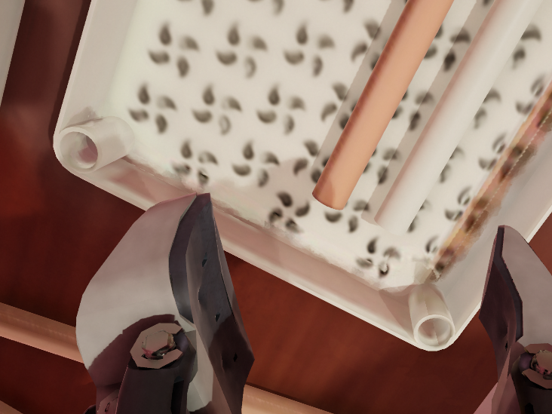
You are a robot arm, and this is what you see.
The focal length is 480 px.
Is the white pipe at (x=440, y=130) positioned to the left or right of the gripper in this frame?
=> right
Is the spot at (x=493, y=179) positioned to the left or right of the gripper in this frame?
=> right
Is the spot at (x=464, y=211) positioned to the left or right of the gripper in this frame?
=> right
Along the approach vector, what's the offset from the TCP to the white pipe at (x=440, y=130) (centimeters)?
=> about 7.1 cm
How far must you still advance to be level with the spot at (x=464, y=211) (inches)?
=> about 2.8 in
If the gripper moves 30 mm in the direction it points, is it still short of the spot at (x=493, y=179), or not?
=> yes
